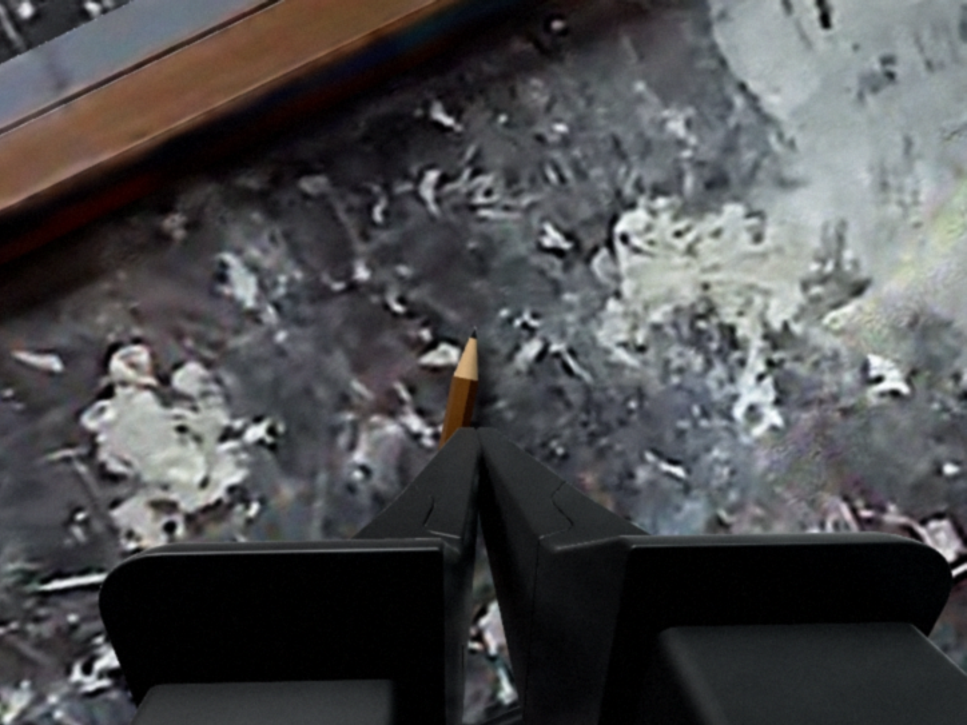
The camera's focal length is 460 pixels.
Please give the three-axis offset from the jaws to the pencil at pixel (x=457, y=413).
Left 0.2 in, up 0.1 in and forward 0.5 in.
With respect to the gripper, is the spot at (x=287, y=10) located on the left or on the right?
Left.
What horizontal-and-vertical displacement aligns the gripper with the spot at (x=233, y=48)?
Left 2.2 in and up 3.5 in.
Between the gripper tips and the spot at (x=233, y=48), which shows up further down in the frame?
The gripper tips.
